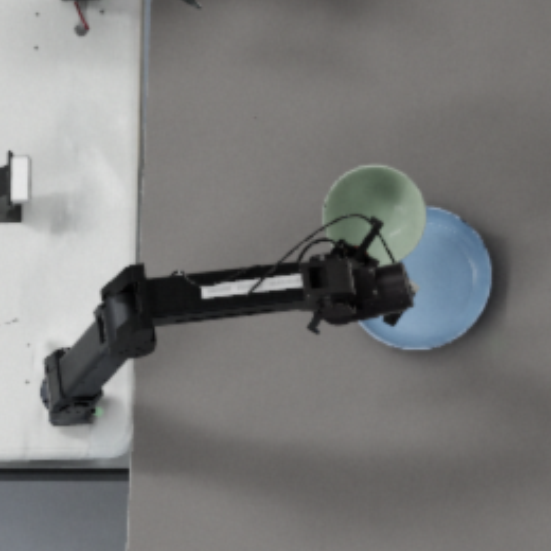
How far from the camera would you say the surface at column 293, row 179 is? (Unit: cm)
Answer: 468
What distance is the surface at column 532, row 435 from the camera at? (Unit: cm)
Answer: 453
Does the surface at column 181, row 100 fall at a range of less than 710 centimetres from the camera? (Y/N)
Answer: Y
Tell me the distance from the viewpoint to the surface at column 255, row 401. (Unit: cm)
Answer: 460
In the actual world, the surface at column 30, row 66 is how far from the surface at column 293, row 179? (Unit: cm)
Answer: 41
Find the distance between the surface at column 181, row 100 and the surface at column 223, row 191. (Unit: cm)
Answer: 15
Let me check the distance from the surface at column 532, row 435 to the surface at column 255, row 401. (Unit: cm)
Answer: 37
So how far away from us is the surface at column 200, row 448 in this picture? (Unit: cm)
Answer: 460
